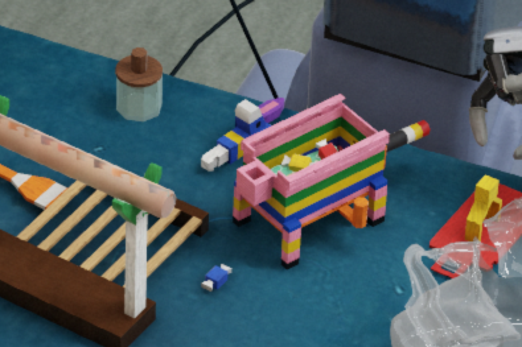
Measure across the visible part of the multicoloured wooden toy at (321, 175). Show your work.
True size ≈ 18.0 cm
Edge pixels: (232, 220), (388, 143)
Size in the image = √((388 − 232)² + (220 − 143)²) = 174 px
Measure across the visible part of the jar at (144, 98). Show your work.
True size ≈ 4.8 cm
Edge pixels: (116, 98), (162, 98)
Size in the image = 162 − 116 = 46 px
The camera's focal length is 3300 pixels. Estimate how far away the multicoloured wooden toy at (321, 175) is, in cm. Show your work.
Distance from the camera = focal length × true size / size in the image = 3300 × 18.0 / 174 = 341.4 cm
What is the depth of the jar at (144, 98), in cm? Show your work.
Distance from the camera = focal length × true size / size in the image = 3300 × 4.8 / 46 = 344.3 cm
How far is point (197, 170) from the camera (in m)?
3.454
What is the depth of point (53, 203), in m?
3.378
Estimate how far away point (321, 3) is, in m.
4.874
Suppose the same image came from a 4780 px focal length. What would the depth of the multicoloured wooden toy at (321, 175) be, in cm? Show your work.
Distance from the camera = focal length × true size / size in the image = 4780 × 18.0 / 174 = 494.5 cm
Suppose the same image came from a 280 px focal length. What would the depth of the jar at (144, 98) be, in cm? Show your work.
Distance from the camera = focal length × true size / size in the image = 280 × 4.8 / 46 = 29.2 cm
